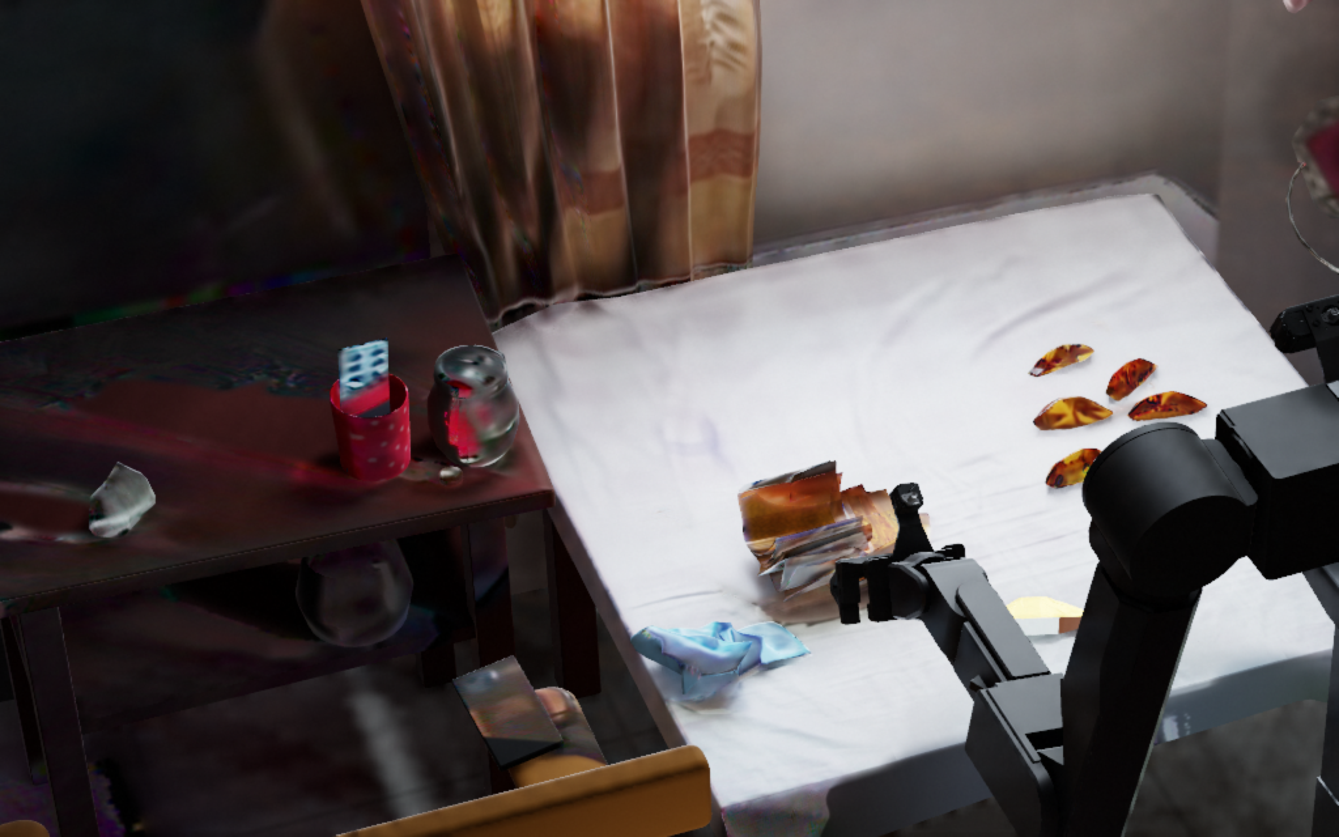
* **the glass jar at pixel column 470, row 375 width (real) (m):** 0.10
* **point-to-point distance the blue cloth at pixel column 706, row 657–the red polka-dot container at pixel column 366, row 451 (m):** 0.47
